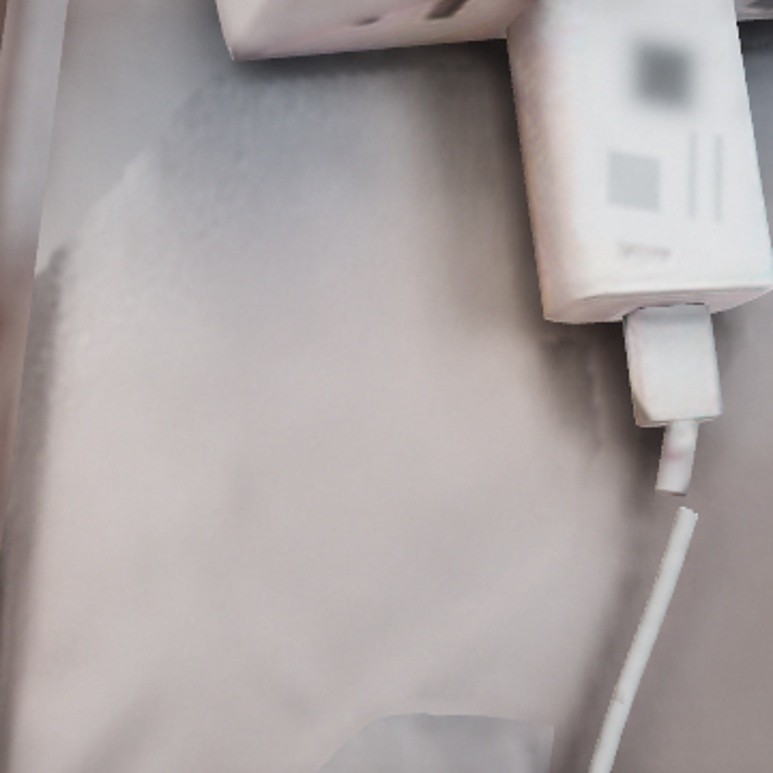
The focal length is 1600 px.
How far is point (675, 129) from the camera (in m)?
0.278
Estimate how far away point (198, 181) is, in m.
0.267
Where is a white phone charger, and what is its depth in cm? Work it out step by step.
Location: (686, 196)
Edges: (537, 259), (768, 226)
Apparent size = √((768 - 537)² + (259 - 226)²) = 233 px
Actual size ≈ 4.1 cm
Distance from the camera = focal length · actual size / apparent size = 1600 · 4.1 / 233 = 28.2 cm
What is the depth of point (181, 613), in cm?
25.2
